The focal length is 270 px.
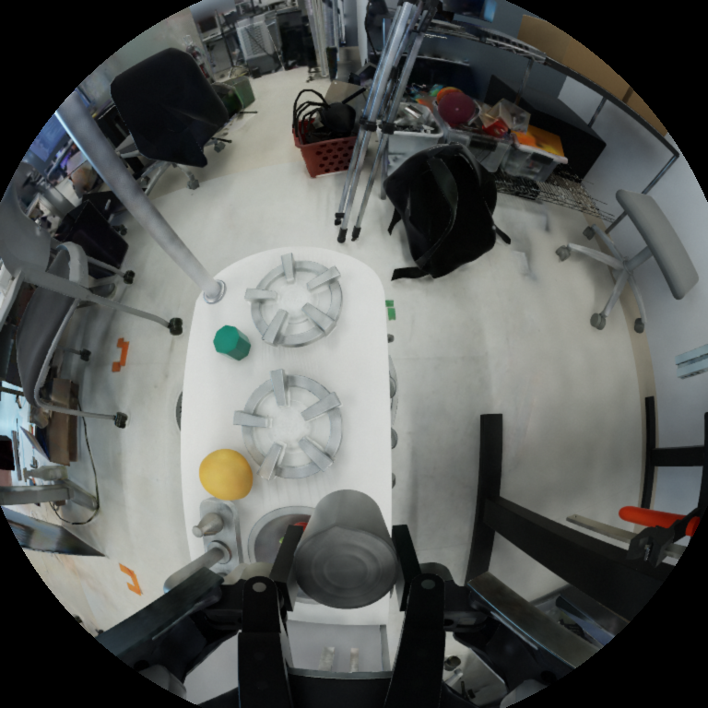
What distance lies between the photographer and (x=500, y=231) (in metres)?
0.86

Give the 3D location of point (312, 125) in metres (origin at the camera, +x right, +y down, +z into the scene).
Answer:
(-0.186, -1.034, 0.879)

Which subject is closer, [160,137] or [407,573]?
[407,573]

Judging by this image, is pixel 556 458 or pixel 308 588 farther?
pixel 556 458

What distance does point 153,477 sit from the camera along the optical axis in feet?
2.34

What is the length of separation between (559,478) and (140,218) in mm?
1202

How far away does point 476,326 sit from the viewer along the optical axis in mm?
812

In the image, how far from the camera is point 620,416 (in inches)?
27.19

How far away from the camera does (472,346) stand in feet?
2.61

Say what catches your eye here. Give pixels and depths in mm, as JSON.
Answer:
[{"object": "toy tap knob", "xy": [206, 524], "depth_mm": 242}, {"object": "grey cylinder", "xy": [341, 529], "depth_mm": 86}, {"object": "yellow round toy", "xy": [221, 477], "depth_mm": 247}, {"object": "grey burner grate", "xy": [300, 424], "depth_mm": 313}, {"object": "green octagonal block", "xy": [234, 344], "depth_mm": 309}]

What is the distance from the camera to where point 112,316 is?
2.946ft

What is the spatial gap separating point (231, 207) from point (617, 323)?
73.82 inches

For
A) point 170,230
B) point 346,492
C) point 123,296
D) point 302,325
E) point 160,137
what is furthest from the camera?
point 123,296

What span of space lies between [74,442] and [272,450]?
138.6 cm

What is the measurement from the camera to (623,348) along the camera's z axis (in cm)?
76.3

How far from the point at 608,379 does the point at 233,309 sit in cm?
130.2

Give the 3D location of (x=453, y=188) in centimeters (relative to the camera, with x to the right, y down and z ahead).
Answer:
(25.1, -41.9, 54.9)

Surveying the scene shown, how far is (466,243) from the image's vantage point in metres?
0.72
